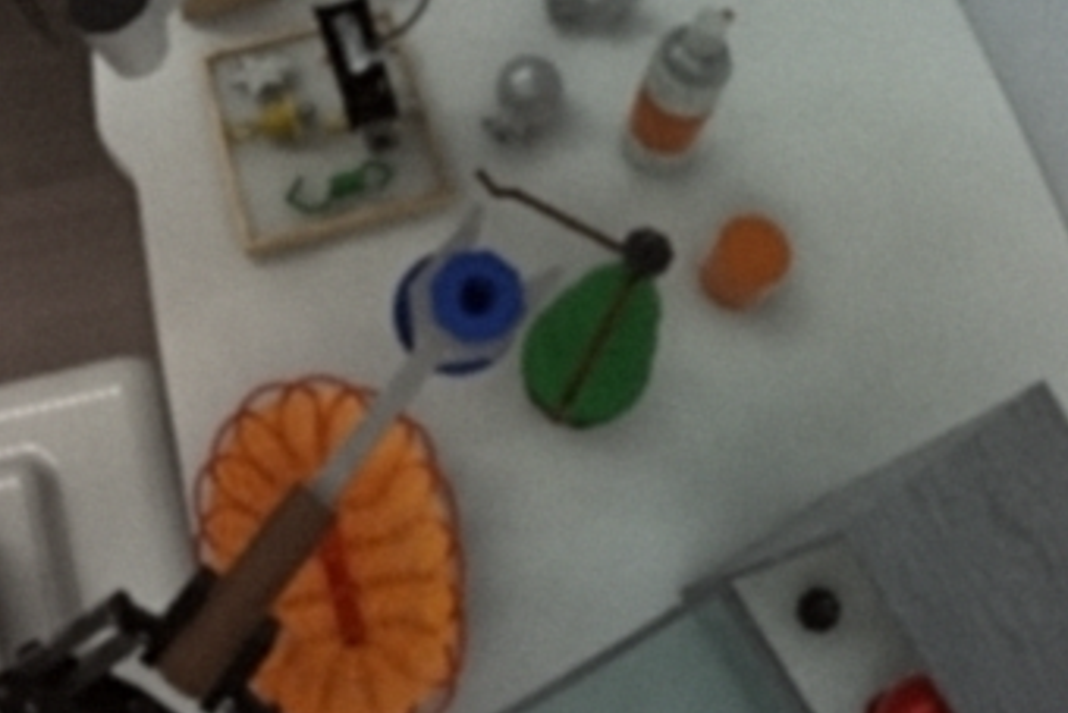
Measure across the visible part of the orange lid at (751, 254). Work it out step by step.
Real size ≈ 5.6 cm
Endpoints: (708, 298), (778, 228)
Size in the image = √((778 − 708)² + (298 − 228)²) = 99 px
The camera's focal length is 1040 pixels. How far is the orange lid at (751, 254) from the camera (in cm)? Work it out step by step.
Distance from the camera = focal length × real size ÷ size in the image = 1040 × 5.6 ÷ 99 = 58.8 cm
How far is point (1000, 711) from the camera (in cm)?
31.1
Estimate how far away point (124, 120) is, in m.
0.566
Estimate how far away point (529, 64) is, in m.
0.581
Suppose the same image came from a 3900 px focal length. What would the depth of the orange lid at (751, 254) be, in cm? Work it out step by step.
Distance from the camera = focal length × real size ÷ size in the image = 3900 × 5.6 ÷ 99 = 220.6 cm
